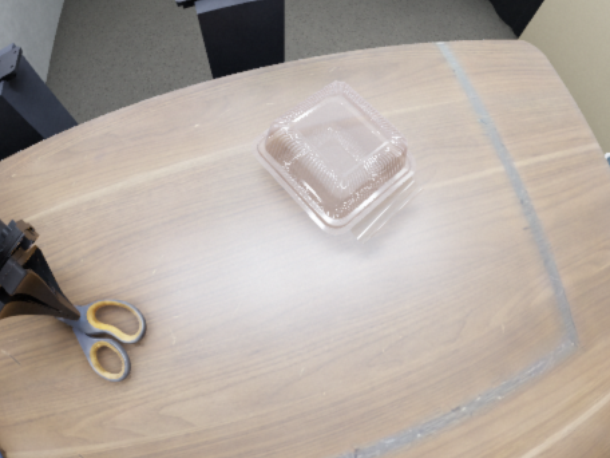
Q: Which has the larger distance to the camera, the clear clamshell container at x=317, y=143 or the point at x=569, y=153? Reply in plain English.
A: For the clear clamshell container at x=317, y=143 versus the point at x=569, y=153, the deeper object is the point at x=569, y=153.
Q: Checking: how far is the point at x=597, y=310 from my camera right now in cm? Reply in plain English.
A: In camera coordinates, the point at x=597, y=310 has a depth of 36.1 centimeters.
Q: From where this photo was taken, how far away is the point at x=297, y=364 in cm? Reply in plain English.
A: From where the picture was taken, the point at x=297, y=364 is about 33.6 centimeters away.
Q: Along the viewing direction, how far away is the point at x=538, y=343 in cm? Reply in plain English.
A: Judging by eye, the point at x=538, y=343 is 34.7 centimeters from the camera.
